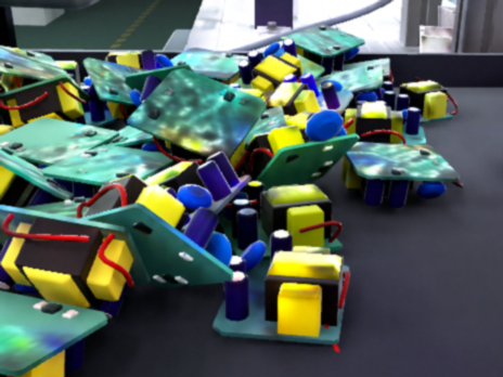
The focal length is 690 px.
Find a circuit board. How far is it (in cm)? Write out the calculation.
Position in the image: (301, 287)
Edges: (233, 280), (345, 296)
Span in the image = √((345 - 233)² + (296 - 280)²) = 113 px
Actual span ≈ 2.9 cm
Depth = focal length × actual span / span in the image = 690 × 2.9 / 113 = 17.7 cm
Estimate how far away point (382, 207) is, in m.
0.248
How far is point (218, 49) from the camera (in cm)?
57.7
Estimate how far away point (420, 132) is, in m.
0.320
